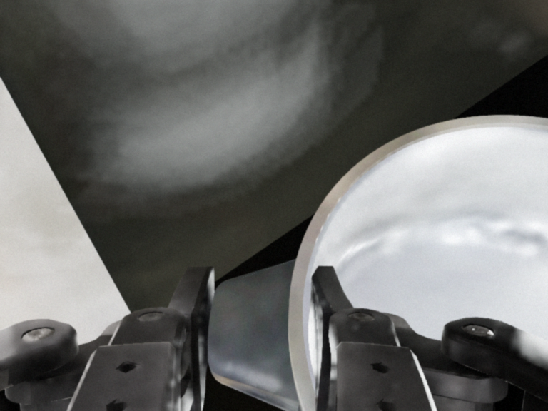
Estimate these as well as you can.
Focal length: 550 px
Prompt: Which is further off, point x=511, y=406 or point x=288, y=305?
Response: point x=288, y=305

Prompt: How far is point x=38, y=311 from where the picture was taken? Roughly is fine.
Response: 6 inches

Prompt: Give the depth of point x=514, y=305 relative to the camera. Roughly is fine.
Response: 7 inches

